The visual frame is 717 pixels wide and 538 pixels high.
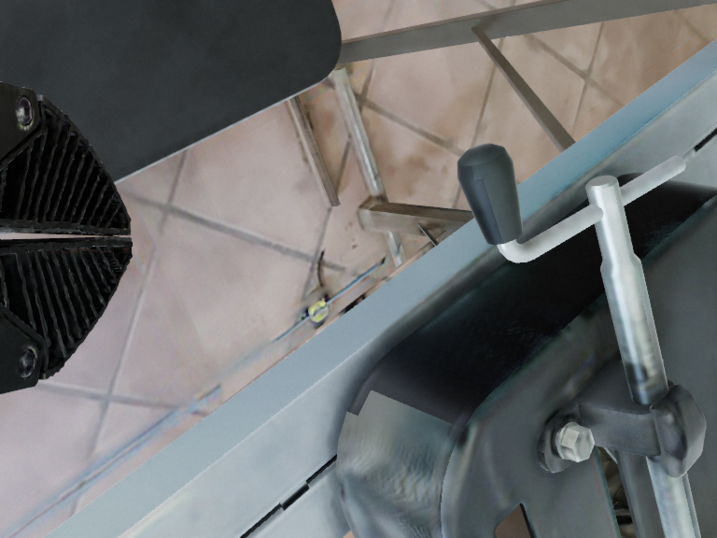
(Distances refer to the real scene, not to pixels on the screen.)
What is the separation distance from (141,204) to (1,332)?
1.128 m

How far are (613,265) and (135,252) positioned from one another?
3.490 feet

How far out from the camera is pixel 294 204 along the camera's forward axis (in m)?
1.402

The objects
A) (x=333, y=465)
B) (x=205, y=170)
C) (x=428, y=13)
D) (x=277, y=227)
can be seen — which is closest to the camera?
(x=333, y=465)

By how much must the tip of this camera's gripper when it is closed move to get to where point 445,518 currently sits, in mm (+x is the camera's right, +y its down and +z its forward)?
(97, 92, 71)

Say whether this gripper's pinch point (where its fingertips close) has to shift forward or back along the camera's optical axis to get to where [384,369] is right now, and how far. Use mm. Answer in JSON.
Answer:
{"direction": "forward", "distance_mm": 108}

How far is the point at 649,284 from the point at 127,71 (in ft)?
2.496

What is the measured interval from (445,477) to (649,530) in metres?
0.131

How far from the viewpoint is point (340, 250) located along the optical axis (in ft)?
4.847

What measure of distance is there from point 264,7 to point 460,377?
2.797ft

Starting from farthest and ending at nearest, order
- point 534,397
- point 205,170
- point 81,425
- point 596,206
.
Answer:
point 205,170 > point 81,425 > point 534,397 > point 596,206

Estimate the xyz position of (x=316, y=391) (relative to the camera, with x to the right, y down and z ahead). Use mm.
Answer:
(-16, 46, 297)

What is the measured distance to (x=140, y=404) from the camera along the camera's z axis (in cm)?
126.4

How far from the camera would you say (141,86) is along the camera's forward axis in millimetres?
940

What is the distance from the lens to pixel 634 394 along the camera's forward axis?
0.279 meters

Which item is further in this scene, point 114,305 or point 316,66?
point 114,305

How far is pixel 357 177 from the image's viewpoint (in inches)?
58.36

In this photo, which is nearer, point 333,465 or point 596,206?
point 596,206

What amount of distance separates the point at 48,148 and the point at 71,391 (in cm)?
112.3

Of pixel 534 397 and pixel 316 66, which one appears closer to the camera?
pixel 534 397

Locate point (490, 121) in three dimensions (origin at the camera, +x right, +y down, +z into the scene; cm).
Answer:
(28.2, -31.4, 168.8)

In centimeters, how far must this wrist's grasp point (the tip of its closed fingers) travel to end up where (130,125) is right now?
78.8

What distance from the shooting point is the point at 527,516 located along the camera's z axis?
0.287 metres

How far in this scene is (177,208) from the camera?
126.5 cm

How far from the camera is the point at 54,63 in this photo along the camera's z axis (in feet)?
2.876

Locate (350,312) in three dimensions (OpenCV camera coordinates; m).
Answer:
(-0.003, 0.019, 0.339)

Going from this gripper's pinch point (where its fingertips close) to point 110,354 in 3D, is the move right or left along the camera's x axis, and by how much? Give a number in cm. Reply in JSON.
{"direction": "left", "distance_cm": 31.7}
